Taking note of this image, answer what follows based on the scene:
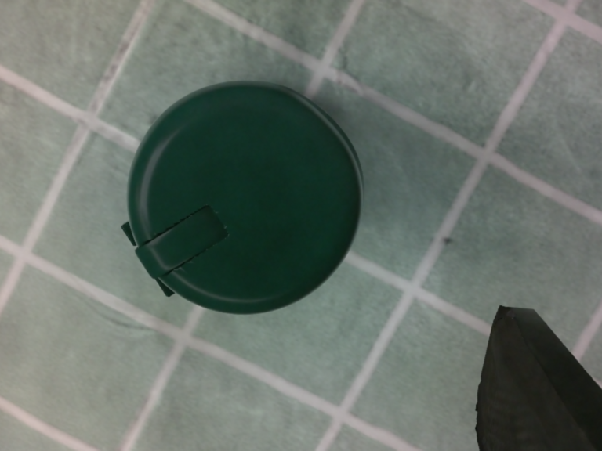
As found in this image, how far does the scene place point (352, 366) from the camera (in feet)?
0.829

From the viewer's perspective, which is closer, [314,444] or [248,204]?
[248,204]

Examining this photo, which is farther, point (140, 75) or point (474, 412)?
point (474, 412)

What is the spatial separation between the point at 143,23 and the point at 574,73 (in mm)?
109

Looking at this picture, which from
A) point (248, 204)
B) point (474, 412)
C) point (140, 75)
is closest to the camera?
point (248, 204)

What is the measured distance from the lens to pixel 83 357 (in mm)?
246

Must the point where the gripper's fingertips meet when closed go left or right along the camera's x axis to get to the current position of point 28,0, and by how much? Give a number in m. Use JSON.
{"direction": "left", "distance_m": 0.059}

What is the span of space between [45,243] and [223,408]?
0.064m

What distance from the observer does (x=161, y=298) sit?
0.244 meters

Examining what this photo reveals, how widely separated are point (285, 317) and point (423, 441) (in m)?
0.051

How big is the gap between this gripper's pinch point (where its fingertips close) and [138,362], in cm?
12.0

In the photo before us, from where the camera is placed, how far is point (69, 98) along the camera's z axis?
236 mm

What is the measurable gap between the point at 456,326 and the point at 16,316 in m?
0.115

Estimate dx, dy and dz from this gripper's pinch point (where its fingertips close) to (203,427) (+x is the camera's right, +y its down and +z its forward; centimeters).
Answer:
(-1.7, 3.5, 12.0)

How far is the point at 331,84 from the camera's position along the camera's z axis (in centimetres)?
24.1

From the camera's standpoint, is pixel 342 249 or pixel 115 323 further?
pixel 115 323

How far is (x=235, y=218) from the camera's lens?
0.141m

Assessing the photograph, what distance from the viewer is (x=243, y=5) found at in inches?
9.20

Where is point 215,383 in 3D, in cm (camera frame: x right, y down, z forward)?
(-2.3, 4.2, 25.0)

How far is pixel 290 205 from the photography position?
0.141m

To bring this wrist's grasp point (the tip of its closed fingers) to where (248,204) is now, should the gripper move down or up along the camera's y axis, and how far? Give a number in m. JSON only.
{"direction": "up", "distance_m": 0.022}

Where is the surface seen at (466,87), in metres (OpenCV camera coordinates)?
(0.042, -0.035, 0.242)

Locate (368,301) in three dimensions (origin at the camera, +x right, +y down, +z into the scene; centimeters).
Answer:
(1.8, 2.0, 25.0)

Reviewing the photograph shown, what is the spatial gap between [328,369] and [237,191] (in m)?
0.121

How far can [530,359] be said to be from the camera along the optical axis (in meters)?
0.116

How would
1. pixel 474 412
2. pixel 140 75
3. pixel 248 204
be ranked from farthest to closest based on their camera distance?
1. pixel 474 412
2. pixel 140 75
3. pixel 248 204
